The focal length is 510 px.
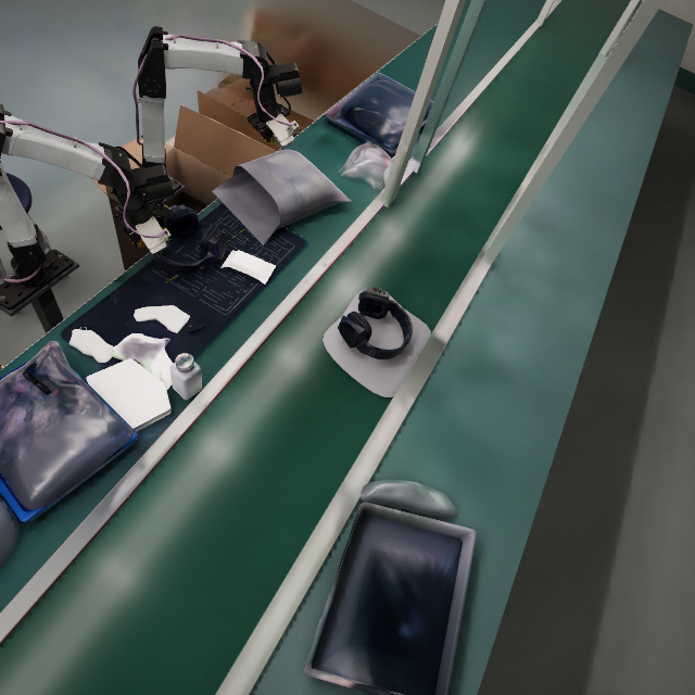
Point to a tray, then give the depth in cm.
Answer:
[402, 632], 103.2 cm

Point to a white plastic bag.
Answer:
(369,167)

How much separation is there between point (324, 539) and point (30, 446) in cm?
61.8

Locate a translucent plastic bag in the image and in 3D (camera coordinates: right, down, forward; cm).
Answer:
(37,459), at (-60.4, 21.9, 99.0)

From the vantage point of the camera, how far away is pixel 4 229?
3.644 ft

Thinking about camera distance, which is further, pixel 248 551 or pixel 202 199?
pixel 202 199

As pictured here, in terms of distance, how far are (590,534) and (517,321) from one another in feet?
3.502

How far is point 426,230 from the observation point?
172.5 cm

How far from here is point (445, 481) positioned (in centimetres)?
123.7

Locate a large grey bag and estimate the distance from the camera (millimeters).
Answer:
[287, 180], 1535 millimeters

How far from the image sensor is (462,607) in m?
1.047

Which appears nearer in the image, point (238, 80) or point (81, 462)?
point (81, 462)

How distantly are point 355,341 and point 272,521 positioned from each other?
19.52 inches

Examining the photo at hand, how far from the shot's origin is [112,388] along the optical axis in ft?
3.821

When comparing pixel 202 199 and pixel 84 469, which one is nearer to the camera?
pixel 84 469

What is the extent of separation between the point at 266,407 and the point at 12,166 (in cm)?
214.3

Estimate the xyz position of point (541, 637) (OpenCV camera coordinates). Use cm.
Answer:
(68.8, 103.1, 180.3)

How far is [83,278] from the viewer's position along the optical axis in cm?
221.0

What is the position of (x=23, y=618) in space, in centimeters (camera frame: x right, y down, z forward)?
(-58.3, 48.7, 91.4)

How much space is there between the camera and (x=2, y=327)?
2.009 metres

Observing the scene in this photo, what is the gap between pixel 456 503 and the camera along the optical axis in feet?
3.977

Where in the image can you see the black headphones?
[376,303]

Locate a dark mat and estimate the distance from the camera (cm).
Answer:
(114, 318), 128.4 cm
